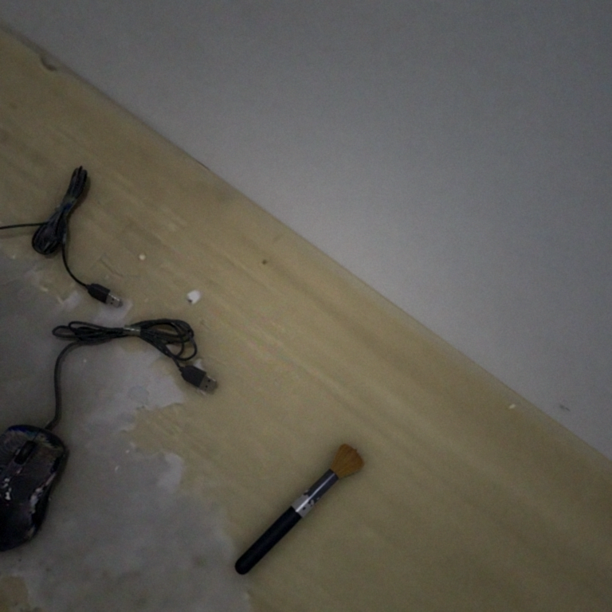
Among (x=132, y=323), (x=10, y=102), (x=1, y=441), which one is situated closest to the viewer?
(x=1, y=441)

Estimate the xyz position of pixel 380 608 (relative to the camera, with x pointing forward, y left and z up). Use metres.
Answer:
(0.519, -0.063, -0.255)

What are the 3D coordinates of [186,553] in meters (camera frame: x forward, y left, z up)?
(0.513, 0.100, -0.207)

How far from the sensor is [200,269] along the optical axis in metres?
0.59

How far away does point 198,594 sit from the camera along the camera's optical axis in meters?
0.51

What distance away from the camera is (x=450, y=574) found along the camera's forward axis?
0.53 meters

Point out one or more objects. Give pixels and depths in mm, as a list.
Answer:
- black handled brush [348, 464]: 531 mm

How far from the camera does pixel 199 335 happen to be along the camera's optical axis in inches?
22.47

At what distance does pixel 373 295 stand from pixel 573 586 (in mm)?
315

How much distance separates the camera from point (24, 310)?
55.8cm

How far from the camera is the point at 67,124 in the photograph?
24.39 inches

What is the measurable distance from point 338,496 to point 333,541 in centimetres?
3.8

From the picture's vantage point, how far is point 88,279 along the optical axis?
0.57 m

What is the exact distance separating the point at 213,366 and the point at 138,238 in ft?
0.48

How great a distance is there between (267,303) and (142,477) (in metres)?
0.19

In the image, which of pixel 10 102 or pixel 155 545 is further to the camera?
pixel 10 102

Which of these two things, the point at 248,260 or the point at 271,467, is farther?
the point at 248,260

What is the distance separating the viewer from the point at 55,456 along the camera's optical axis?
50.2 centimetres
